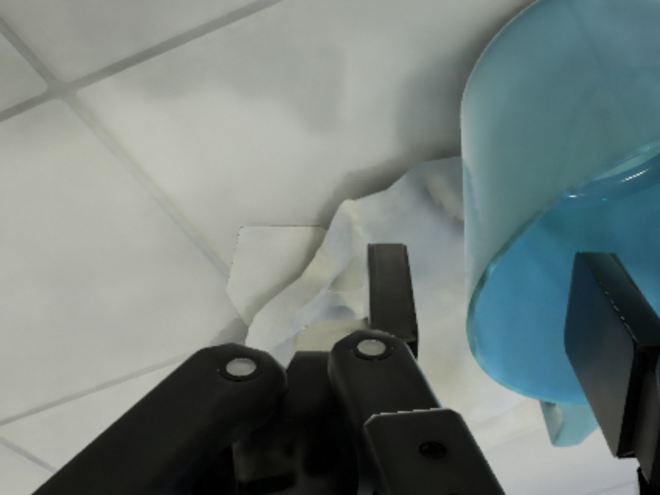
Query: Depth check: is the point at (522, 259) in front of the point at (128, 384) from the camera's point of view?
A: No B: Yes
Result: B
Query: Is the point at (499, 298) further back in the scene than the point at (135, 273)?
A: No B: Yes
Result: A
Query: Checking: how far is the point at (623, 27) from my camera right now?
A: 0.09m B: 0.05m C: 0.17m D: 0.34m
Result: C
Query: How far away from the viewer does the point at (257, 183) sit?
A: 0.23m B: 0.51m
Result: A
